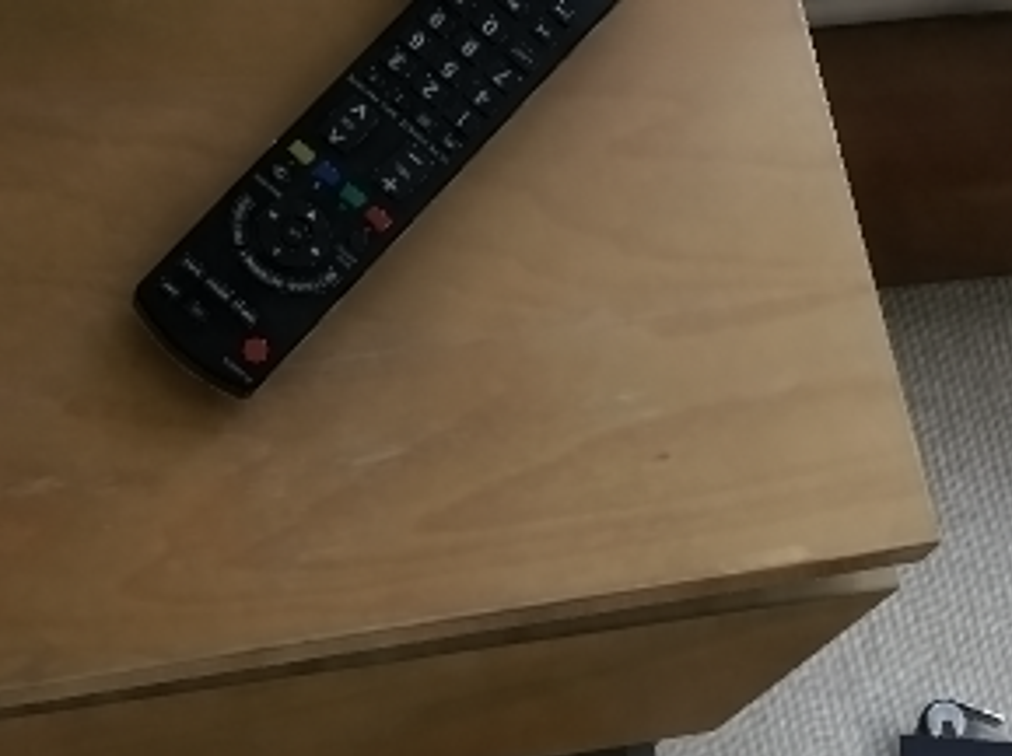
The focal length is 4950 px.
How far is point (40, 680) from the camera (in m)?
1.54
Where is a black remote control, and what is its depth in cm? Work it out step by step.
Pixel: (278, 295)
Edge pixels: (314, 102), (427, 208)
Apparent size = sqrt((427 - 314)^2 + (208 - 102)^2) = 155 px
Actual size: about 5.0 cm
Distance = focal length * actual size / apparent size = 4950 * 5.0 / 155 = 159.7 cm
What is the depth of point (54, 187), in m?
1.58
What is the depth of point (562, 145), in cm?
164.5
